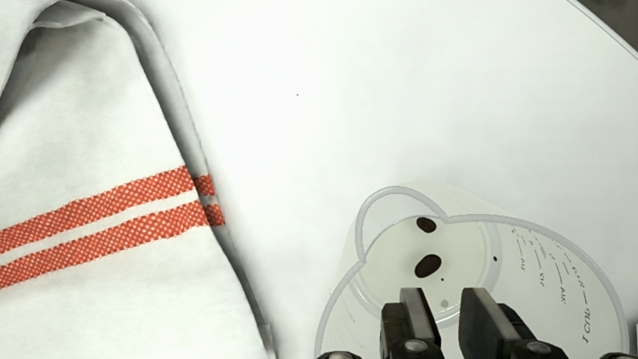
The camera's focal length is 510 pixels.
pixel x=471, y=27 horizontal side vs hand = right
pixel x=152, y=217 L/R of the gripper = left
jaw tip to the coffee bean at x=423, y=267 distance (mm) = 47
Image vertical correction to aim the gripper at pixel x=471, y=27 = up
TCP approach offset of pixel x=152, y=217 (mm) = 41
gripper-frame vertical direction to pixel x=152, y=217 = up
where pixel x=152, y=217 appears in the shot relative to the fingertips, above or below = above
